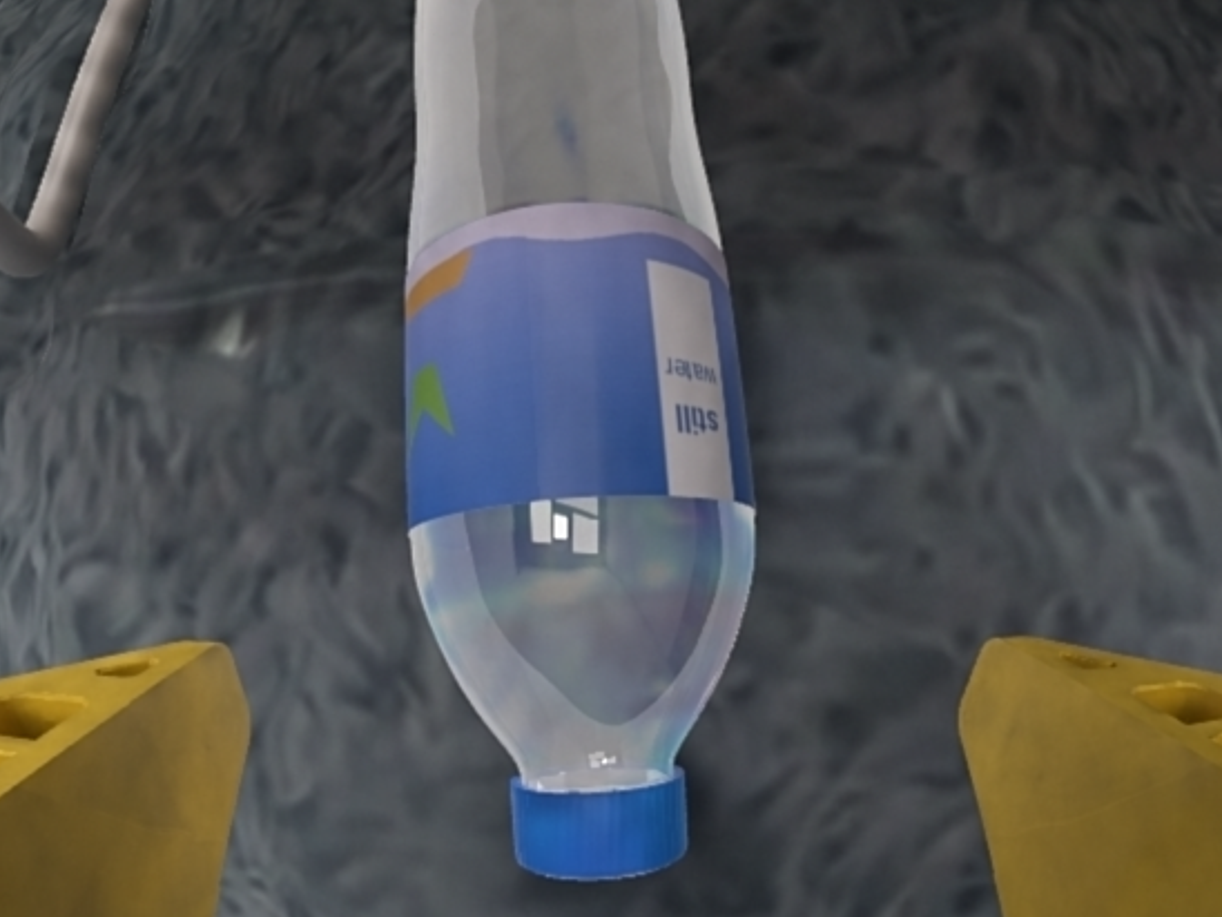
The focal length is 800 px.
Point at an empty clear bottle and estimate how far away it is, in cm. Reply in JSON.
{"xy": [574, 3], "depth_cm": 12.1}
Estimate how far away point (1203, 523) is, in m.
0.125
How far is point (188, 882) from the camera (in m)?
0.073
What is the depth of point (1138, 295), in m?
0.134
